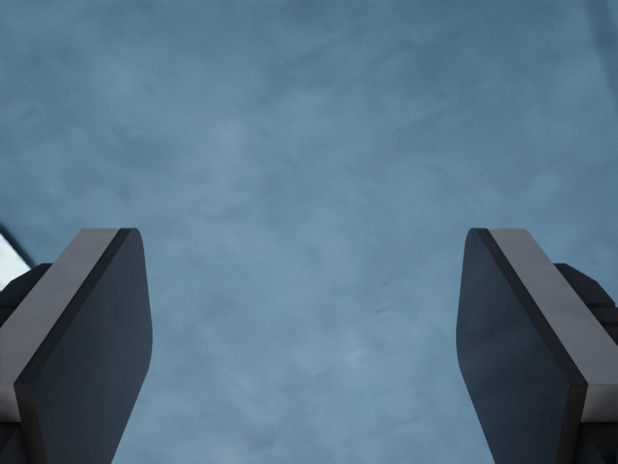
[request] Pixel 77,422 is how far from the camera? A rough figure will do.
[reply] 7 centimetres
[request] Pixel 520,402 is less than 10 centimetres from camera, true?
[reply] yes
[request] How far are pixel 49,412 and pixel 520,402 from each other? A rough figure will do.
[reply] 5 centimetres
[request] What's the depth of pixel 9,339 in this frame? A rough figure will do.
[reply] 6 centimetres
[request] If I'm looking through this camera, how far away is pixel 527,321? A rough figure will do.
[reply] 7 centimetres
[request] i need the depth for pixel 49,412
A rough figure will do.
[reply] 6 centimetres
[request] Estimate how far from the lens pixel 499,392 is. A rough figure will do.
[reply] 8 centimetres
